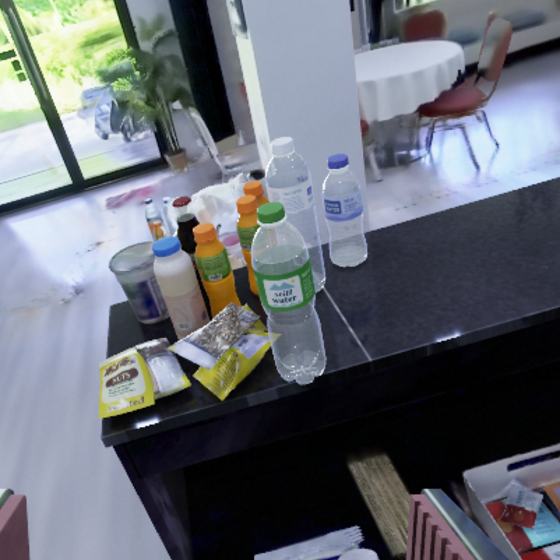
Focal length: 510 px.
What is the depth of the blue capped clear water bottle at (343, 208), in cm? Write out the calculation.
Real size ≈ 15.9 cm
Endpoints: (339, 169), (349, 266)
Size in the image = sqrt((349 - 339)^2 + (266 - 169)^2) = 98 px
Distance from the camera = focal length * real size / size in the image = 510 * 15.9 / 98 = 82.7 cm
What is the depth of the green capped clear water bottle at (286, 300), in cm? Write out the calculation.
Real size ≈ 6.1 cm
Endpoints: (262, 306), (315, 294)
Size in the image = sqrt((315 - 262)^2 + (306 - 294)^2) = 54 px
Distance from the camera = focal length * real size / size in the image = 510 * 6.1 / 54 = 57.6 cm
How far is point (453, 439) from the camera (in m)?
0.980
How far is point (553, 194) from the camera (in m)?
0.863
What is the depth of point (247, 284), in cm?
86.8
